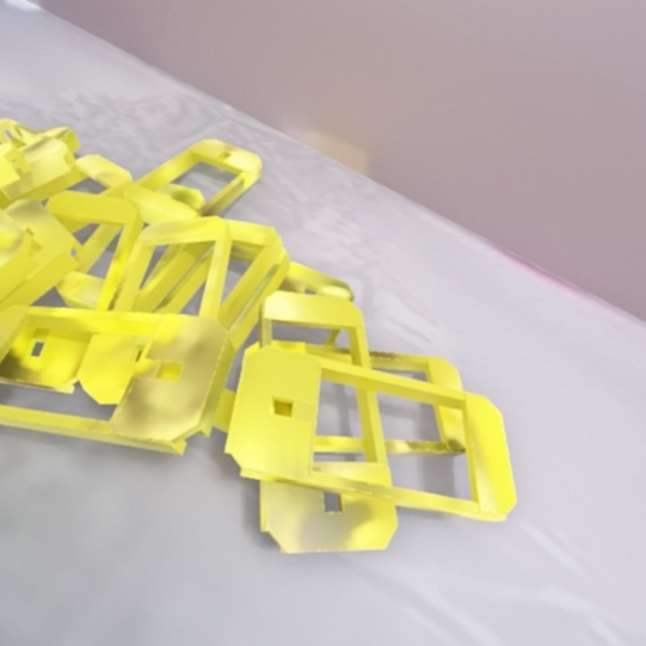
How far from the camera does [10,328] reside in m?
0.072

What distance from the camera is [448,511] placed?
71 millimetres

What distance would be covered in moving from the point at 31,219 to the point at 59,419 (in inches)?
2.61

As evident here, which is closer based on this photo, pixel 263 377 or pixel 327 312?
pixel 263 377

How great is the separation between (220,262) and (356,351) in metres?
0.044

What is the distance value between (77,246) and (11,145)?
3.3 cm

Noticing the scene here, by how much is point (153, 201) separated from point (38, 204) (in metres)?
0.033

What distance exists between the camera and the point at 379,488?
67 millimetres

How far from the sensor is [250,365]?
0.072 metres

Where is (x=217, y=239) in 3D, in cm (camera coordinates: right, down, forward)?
(-3.1, -2.4, 10.1)

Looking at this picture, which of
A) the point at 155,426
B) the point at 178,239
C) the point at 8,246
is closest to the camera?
the point at 155,426

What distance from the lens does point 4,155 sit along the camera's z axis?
88 mm

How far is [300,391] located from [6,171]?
0.099m

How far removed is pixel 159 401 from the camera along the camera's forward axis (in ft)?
0.192

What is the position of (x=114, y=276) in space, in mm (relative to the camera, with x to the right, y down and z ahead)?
(-61, -14, 95)

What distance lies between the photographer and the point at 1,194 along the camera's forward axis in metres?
0.101

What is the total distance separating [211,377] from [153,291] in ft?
0.165

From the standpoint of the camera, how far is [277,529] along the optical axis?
0.061 metres

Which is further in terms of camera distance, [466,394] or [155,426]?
[466,394]

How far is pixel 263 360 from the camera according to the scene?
0.242 ft

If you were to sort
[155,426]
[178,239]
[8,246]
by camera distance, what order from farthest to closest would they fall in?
[178,239] → [8,246] → [155,426]

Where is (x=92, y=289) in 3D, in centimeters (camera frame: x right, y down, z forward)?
(-7.0, -1.0, 9.9)

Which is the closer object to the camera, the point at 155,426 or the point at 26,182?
the point at 155,426
